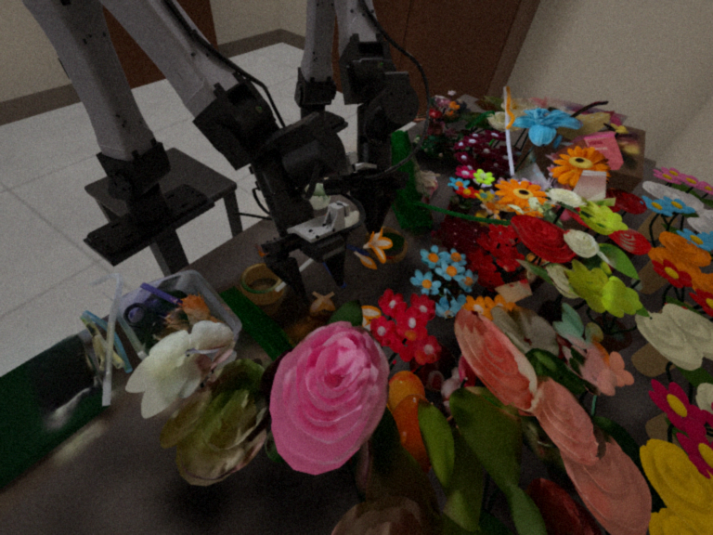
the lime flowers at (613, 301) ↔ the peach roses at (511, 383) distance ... 174 mm
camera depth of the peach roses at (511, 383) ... 337 mm
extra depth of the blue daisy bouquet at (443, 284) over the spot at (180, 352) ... 182 mm
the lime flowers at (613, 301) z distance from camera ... 397 mm
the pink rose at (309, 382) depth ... 317 mm
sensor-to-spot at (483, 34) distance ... 1595 mm
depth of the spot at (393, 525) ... 275 mm
